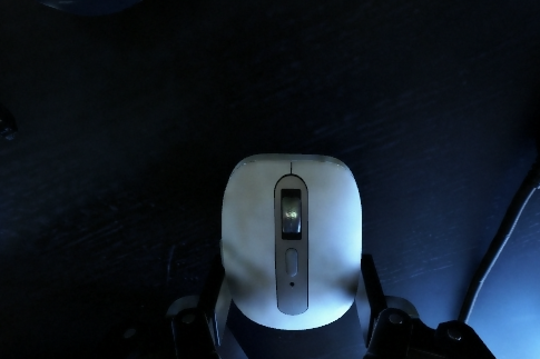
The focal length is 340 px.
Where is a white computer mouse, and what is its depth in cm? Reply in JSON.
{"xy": [301, 280], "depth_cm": 13.6}
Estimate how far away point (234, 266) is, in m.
0.140
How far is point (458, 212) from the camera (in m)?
0.179
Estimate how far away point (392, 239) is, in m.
0.189
